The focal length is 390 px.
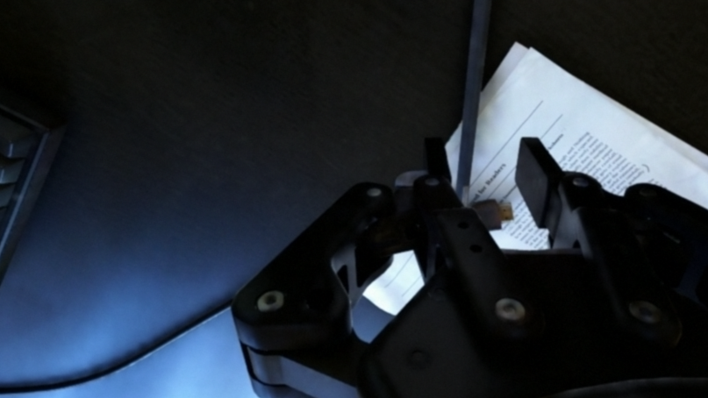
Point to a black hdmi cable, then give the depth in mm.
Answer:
[96,376], 407 mm

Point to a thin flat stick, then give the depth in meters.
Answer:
(480, 46), 0.193 meters

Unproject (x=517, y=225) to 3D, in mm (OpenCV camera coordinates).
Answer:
(117, 18, 266)

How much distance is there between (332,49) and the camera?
0.215 metres

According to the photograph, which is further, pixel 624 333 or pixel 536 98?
pixel 536 98

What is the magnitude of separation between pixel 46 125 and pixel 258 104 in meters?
0.114

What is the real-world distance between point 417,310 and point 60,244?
32.7 centimetres

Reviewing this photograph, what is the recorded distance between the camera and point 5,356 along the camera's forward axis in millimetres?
411

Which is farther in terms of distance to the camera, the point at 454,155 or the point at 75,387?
the point at 75,387

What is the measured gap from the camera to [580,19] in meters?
0.189

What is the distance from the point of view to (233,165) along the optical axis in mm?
266

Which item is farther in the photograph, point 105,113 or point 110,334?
point 110,334

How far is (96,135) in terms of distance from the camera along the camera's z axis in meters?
0.264

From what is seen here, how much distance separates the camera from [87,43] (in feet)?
0.756

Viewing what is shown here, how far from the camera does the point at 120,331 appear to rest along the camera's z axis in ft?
1.238

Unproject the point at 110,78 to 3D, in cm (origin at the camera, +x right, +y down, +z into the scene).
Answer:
(-13.5, -7.0, 24.1)

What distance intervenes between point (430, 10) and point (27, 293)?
1.238ft

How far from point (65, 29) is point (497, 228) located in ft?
0.898

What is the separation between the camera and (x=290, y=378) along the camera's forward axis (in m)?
0.087
